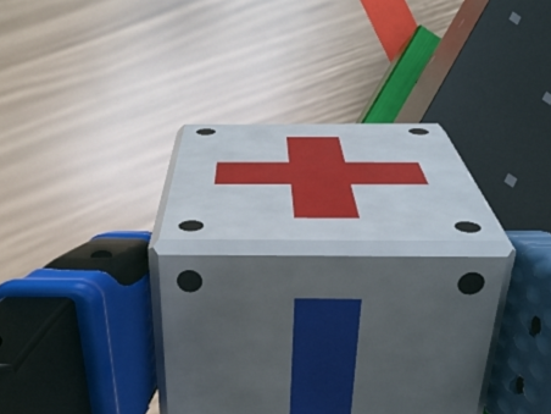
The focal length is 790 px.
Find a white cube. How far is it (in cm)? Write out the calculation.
Location: (349, 265)
Edges: (152, 315), (502, 315)
Apparent size = 502 − 152 = 350 px
Actual size ≈ 4.7 cm
Distance = focal length × actual size / apparent size = 790 × 4.7 / 350 = 10.6 cm
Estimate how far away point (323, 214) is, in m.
0.109
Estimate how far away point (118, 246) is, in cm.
10.6
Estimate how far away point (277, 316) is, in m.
0.107
